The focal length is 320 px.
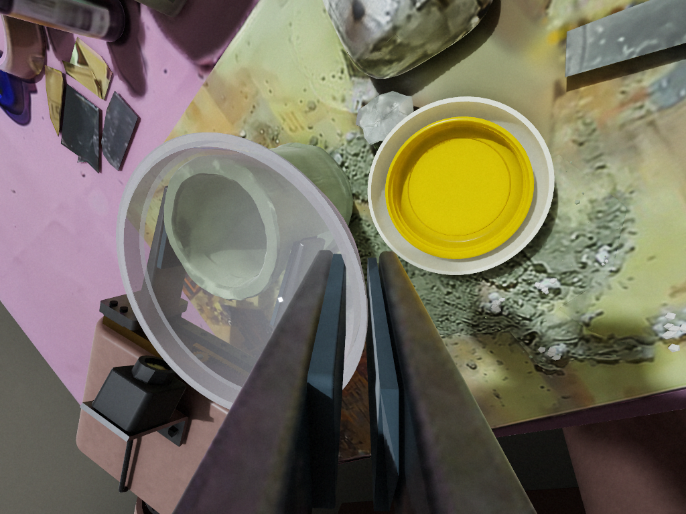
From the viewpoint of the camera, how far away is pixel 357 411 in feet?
0.834

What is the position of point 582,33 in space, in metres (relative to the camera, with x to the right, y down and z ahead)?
(0.096, -0.089, 0.126)

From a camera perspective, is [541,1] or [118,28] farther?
[118,28]

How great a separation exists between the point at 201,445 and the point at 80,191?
0.914 ft

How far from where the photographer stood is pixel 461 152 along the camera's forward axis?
0.508 feet

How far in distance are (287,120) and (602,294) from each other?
0.200 meters

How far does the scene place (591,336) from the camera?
0.169 meters

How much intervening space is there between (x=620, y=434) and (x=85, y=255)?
69.9 centimetres

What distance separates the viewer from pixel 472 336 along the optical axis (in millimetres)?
196

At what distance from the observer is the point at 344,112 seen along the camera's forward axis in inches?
7.13

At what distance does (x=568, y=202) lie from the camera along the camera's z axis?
152 mm

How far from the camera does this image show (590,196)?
0.149 m

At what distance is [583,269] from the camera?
159mm

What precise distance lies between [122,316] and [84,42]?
0.718 ft

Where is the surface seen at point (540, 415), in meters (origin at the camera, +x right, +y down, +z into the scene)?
(0.123, 0.099, 0.195)

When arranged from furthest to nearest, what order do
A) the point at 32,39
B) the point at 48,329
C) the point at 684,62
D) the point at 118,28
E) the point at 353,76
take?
the point at 48,329 → the point at 32,39 → the point at 118,28 → the point at 353,76 → the point at 684,62

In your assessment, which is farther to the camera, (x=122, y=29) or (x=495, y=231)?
(x=122, y=29)
